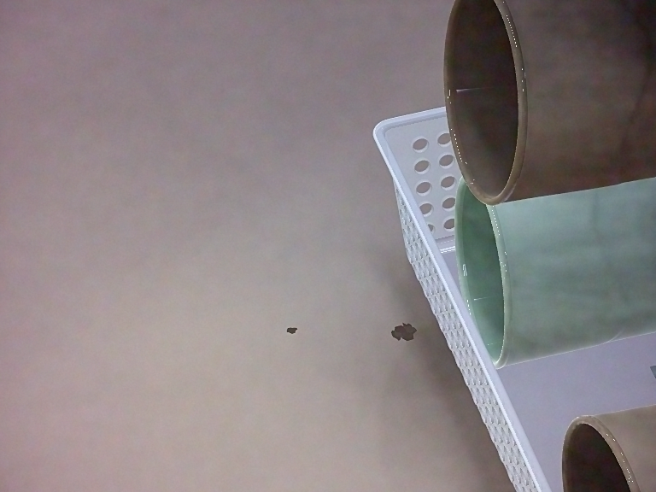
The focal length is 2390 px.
3D dist the point at 21,214 to the point at 8,425: 14.2 centimetres
lens-to-point at 378,67 distance: 123.8 centimetres
which farther the point at 349,348 or the point at 145,35: the point at 145,35
the point at 21,214 z-depth: 117.2 centimetres
depth of the point at 592,290: 102.1 centimetres
